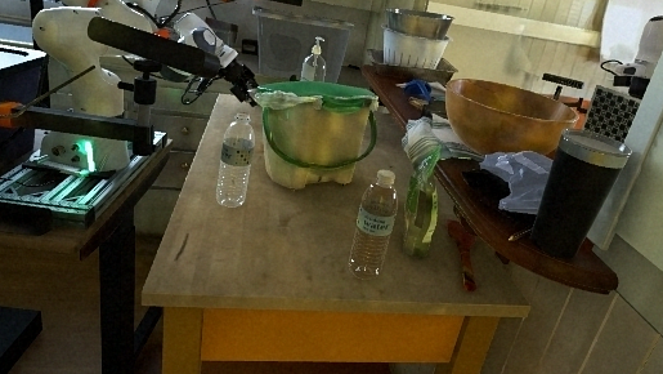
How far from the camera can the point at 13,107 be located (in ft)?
1.801

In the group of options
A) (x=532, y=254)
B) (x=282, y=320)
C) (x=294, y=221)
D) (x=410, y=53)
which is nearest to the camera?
(x=532, y=254)

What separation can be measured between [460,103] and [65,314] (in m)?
1.680

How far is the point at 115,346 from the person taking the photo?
1.419 meters

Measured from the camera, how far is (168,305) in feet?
2.365

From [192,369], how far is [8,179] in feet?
2.072

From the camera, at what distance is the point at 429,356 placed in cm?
92.8

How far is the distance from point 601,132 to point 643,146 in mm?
985

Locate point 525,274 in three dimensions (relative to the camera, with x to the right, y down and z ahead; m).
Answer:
(0.375, 0.160, 0.877)

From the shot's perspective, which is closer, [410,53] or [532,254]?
[532,254]

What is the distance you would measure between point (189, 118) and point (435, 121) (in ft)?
4.180

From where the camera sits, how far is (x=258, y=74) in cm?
193.9

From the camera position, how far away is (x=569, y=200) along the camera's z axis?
0.633 m

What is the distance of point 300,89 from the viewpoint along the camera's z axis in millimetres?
984

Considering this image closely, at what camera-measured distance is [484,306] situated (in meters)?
0.801

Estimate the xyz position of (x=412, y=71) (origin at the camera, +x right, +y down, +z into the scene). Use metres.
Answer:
(0.288, -0.409, 1.539)

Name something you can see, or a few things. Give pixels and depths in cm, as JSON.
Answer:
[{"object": "water bottle", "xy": [362, 253], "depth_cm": 77.9}, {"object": "black tumbler", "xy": [579, 196], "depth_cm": 62.4}]
